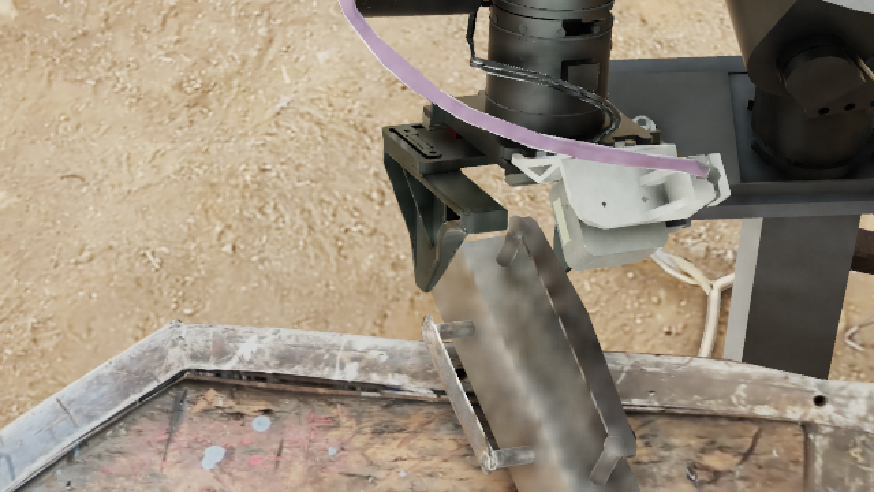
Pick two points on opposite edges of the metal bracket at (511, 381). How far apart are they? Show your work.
True size ~ 7.8 cm
Edge pixels: (453, 407), (599, 343)
Size in the image = sqrt((599 - 453)**2 + (407 - 343)**2) = 159 px
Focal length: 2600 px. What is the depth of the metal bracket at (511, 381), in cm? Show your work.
Depth = focal length * true size / size in the image = 2600 * 7.8 / 159 = 127.5 cm
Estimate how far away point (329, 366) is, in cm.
129.5
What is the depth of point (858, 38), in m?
1.23
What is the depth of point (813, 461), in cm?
126.3
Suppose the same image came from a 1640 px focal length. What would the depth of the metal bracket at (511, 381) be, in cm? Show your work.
Depth = focal length * true size / size in the image = 1640 * 7.8 / 159 = 80.5 cm
